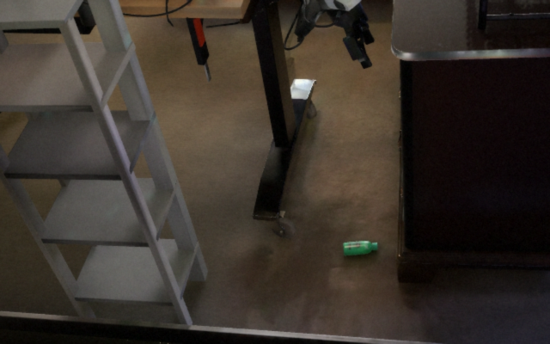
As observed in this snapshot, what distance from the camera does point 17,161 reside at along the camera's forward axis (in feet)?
5.46

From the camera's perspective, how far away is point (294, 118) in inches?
91.16

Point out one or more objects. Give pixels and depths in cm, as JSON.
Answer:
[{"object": "small green bottle", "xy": [353, 248], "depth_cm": 212.4}]

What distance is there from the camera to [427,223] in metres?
1.89

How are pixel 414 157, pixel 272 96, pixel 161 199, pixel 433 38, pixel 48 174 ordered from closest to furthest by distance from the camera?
pixel 433 38
pixel 48 174
pixel 414 157
pixel 161 199
pixel 272 96

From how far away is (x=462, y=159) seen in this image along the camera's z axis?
5.609 feet

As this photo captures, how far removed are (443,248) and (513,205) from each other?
0.24m

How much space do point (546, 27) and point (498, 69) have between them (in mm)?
121

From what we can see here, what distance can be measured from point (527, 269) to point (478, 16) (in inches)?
29.16

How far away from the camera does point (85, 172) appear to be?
1.61 meters

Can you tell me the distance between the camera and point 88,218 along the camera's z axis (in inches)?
72.17

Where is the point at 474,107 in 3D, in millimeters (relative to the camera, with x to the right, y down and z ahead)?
(432, -138, 1596)

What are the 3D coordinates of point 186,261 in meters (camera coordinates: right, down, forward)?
(-0.243, 0.245, 2.016)

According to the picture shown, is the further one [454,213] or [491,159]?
[454,213]

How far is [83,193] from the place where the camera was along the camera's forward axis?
1.90 metres

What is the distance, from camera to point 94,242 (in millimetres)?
1783

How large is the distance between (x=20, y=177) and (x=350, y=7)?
813 mm

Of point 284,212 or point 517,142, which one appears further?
point 284,212
